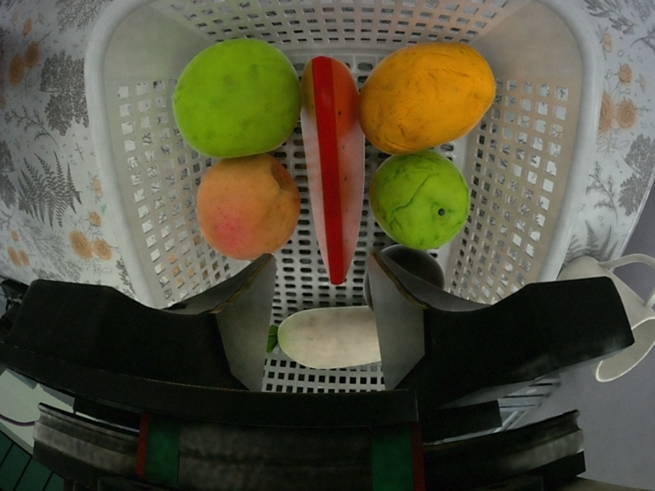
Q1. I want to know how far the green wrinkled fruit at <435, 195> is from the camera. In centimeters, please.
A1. 17.1 centimeters

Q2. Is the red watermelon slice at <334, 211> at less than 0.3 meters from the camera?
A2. Yes

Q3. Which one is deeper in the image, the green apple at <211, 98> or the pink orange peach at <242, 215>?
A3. The pink orange peach

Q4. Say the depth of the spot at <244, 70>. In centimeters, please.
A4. 13.7 centimeters

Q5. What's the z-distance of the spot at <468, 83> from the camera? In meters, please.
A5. 0.141 meters

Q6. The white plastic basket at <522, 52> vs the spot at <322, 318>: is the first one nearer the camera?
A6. Yes

